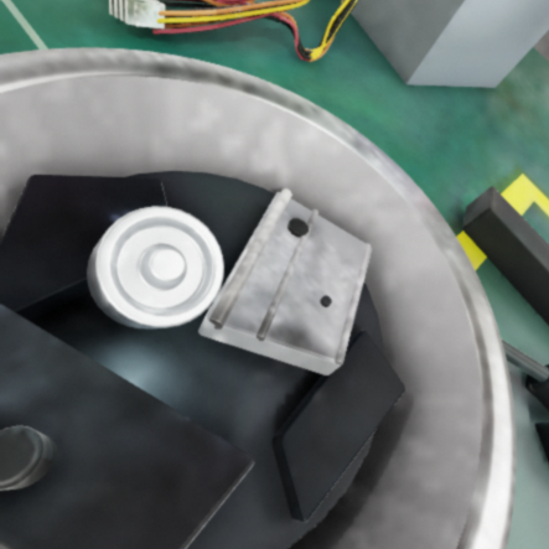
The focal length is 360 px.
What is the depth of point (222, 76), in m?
0.12
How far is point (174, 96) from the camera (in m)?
0.11
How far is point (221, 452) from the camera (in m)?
0.07
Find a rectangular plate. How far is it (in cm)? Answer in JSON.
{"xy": [267, 289], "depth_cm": 9.6}
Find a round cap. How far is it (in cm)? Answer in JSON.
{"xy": [148, 290], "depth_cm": 8.1}
